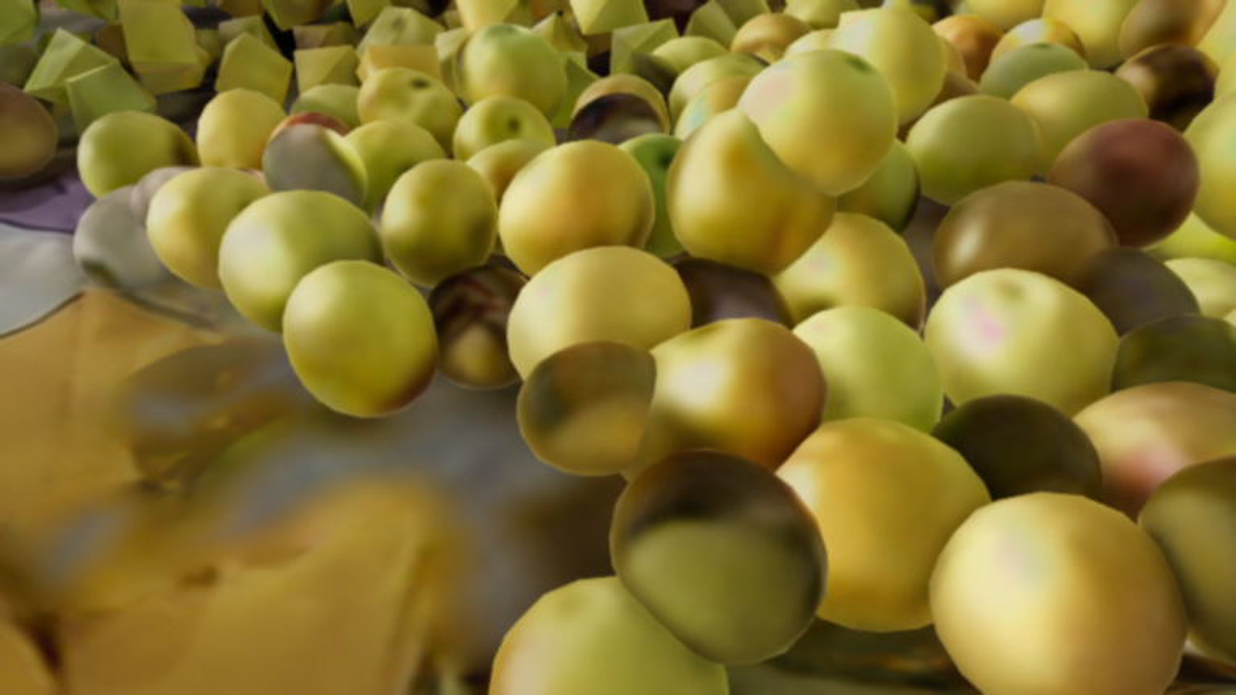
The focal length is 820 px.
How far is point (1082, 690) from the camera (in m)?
0.113
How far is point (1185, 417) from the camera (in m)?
0.142
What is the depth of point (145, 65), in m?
0.356
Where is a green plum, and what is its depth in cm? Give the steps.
Location: (356, 335)
Opposite edges: (361, 260), (361, 416)
Size in pixels = 416 - 260 = 156 px
Actual size ≈ 3.8 cm
Depth = focal length * actual size / size in pixels = 820 * 3.8 / 156 = 20.0 cm
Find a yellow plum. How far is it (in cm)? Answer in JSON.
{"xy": [1054, 608], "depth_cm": 11.4}
